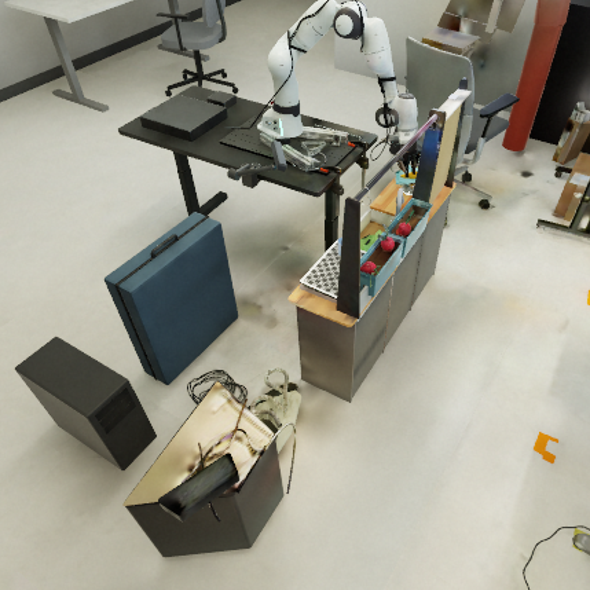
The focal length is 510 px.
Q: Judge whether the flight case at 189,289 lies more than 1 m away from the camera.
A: Yep.
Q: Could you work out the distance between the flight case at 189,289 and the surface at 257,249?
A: Approximately 0.92 m.
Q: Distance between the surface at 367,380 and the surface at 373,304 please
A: Approximately 0.50 m.
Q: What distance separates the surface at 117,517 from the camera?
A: Approximately 1.97 m.
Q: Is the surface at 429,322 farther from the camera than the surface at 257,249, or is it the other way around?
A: The surface at 257,249.
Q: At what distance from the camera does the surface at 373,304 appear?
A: Approximately 2.05 m.
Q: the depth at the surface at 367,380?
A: Approximately 2.39 m.
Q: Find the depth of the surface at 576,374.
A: Approximately 2.35 m.
